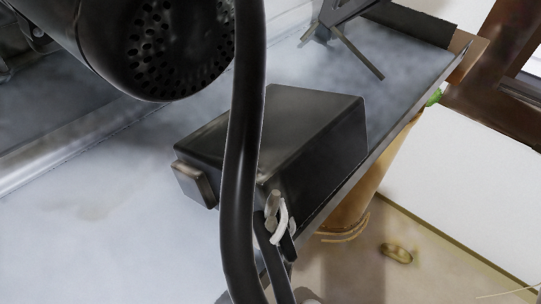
Out of the thick black cable located at [251, 109] and the point at [528, 1], closest to the camera is the thick black cable located at [251, 109].
A straight line from the hex key located at [372, 68] to the thick black cable located at [251, 109] would be 0.253 m long.
The point at [256, 85] has a depth from the camera of 0.069 m.
The actual distance between the point at [400, 212] and the point at [279, 210] is close to 1.315 m.
Between the hex key located at [372, 68] and the point at [400, 212], the one closer to the camera is the hex key located at [372, 68].
The point at [34, 281] lies at roughly 0.167 m from the camera.
The image puts the point at [248, 145] at a depth of 0.068 m.
